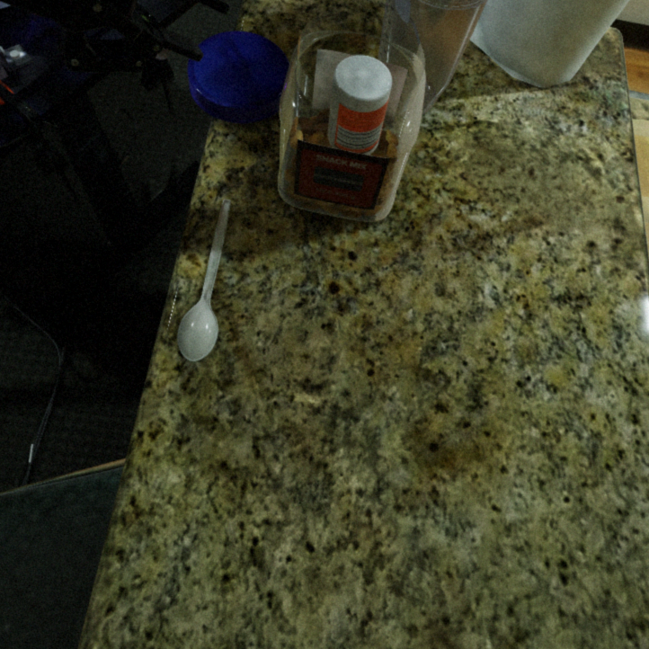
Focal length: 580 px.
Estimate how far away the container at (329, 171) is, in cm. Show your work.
Real span ≈ 19.2 cm
Opposite edges: (329, 214), (371, 8)
Span in the image = √((371 - 329)² + (214 - 8)²) = 210 px
Depth = focal length × real span / span in the image = 580 × 19.2 / 210 = 53.0 cm
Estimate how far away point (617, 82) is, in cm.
74.4
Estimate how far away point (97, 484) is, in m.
0.788
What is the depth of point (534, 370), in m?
0.571
